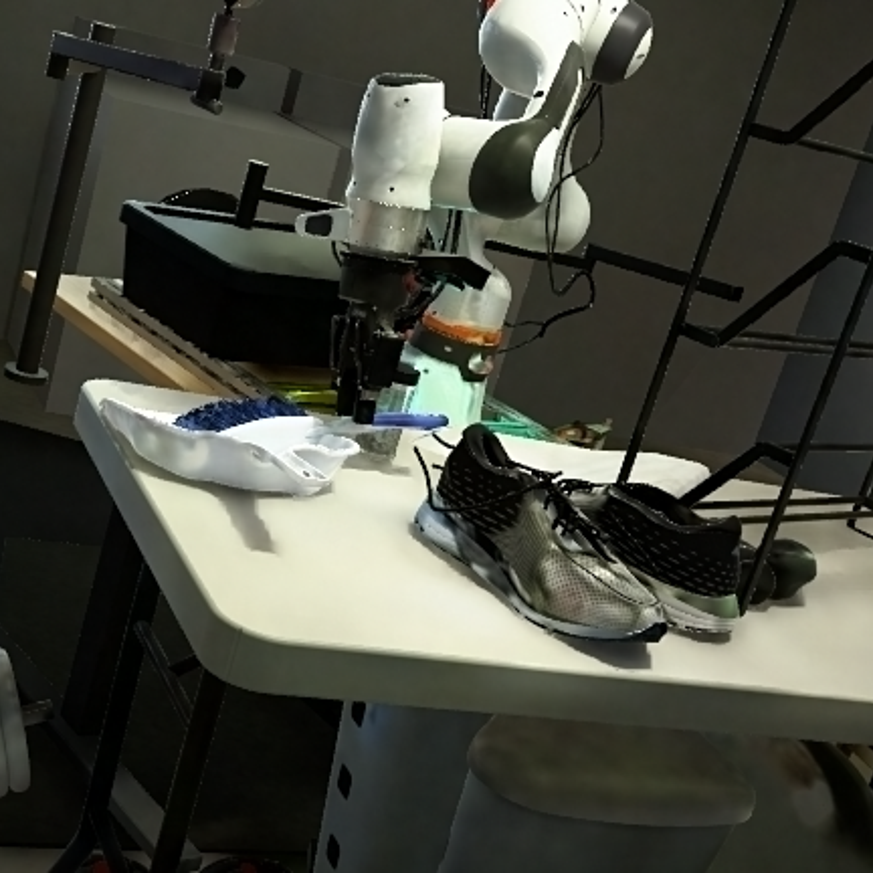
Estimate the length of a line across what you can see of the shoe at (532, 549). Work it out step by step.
Real size ≈ 10.8 cm
Edge pixels: (499, 591), (572, 501)
Apparent size = sqrt((572 - 499)^2 + (591 - 501)^2) = 116 px
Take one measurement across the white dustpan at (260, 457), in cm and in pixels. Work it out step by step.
Real size ≈ 20.9 cm
Edge pixels: (125, 435), (337, 470)
Apparent size = sqrt((337 - 125)^2 + (470 - 435)^2) = 215 px
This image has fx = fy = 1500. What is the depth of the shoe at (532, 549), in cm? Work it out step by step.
Distance from the camera = focal length * real size / apparent size = 1500 * 10.8 / 116 = 139.7 cm
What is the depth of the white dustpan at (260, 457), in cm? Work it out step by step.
Distance from the camera = focal length * real size / apparent size = 1500 * 20.9 / 215 = 145.8 cm
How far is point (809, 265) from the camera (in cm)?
138.3
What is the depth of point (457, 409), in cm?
215.8
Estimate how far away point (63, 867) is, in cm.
170.0
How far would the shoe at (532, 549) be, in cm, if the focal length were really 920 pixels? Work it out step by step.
Distance from the camera = focal length * real size / apparent size = 920 * 10.8 / 116 = 85.7 cm
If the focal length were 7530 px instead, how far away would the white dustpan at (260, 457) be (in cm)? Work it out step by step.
Distance from the camera = focal length * real size / apparent size = 7530 * 20.9 / 215 = 732.0 cm
